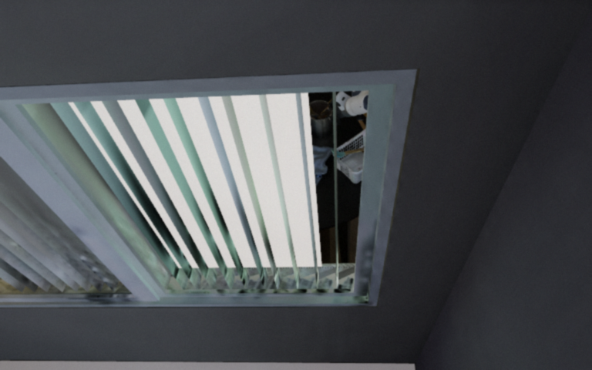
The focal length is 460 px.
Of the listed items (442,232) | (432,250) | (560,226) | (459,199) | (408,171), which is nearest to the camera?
(560,226)

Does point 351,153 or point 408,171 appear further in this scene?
point 351,153

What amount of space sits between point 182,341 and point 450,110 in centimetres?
191.3

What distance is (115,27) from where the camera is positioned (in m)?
0.817

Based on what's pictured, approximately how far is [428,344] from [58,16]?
2.045m

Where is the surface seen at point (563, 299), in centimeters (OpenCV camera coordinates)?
(50.8, 21.7, 87.9)

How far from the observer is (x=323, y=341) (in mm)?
2305

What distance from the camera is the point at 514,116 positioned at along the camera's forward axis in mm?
973

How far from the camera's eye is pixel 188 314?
6.673 feet

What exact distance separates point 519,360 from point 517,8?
803 mm

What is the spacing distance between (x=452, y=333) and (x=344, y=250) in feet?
3.125

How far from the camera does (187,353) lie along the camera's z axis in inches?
100.28

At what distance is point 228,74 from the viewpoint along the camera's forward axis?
89.8 centimetres

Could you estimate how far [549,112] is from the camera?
0.916 meters

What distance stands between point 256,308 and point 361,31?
141.2cm

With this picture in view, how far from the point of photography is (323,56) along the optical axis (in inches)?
33.75

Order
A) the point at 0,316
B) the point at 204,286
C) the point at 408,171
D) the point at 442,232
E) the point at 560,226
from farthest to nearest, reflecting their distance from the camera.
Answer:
the point at 0,316, the point at 204,286, the point at 442,232, the point at 408,171, the point at 560,226

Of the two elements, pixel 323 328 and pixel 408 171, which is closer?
pixel 408 171

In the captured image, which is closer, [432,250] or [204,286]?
[432,250]

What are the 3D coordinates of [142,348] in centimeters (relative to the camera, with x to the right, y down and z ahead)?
(-82.4, 87.4, 248.4)

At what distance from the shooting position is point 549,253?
931 mm

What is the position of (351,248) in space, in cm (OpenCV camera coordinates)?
(36.3, 41.3, 301.0)

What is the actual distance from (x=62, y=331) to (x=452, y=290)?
1840 millimetres
